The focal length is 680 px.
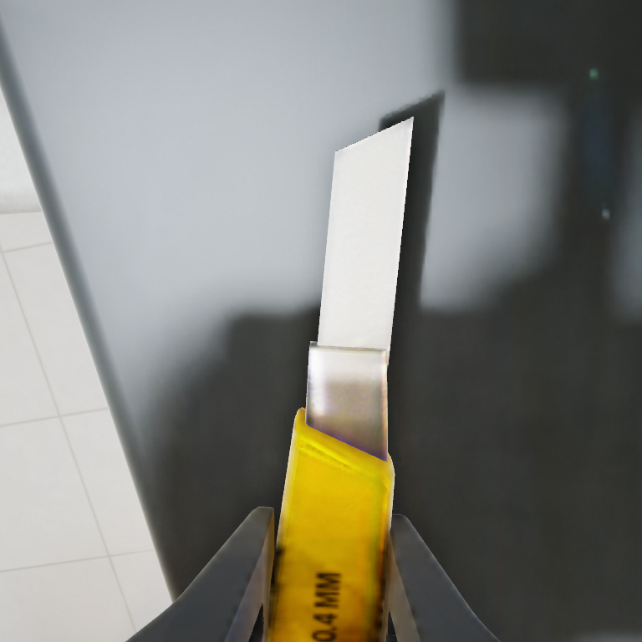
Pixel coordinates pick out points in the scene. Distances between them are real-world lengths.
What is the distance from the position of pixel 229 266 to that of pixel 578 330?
0.204 feet

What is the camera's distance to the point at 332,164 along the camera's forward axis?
0.113 metres

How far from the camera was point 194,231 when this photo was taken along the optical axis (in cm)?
11.8

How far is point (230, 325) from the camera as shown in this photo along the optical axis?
123mm

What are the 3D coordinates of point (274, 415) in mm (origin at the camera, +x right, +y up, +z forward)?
(-9, -18, 129)

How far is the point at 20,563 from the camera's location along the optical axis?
1117 mm

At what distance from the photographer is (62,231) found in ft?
0.393

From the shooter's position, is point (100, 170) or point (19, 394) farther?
point (19, 394)

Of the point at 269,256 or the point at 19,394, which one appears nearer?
the point at 269,256

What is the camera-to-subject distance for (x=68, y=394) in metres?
1.007

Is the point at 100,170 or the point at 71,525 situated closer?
the point at 100,170

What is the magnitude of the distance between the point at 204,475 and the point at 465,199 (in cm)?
7.2

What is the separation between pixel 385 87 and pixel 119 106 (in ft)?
0.142

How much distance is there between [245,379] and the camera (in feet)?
0.416

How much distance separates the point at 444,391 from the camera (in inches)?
4.94

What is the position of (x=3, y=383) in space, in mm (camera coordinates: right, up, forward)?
(-467, -92, 1007)

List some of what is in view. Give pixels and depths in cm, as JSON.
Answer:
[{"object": "yellow utility knife", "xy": [336, 494], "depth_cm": 9.9}]
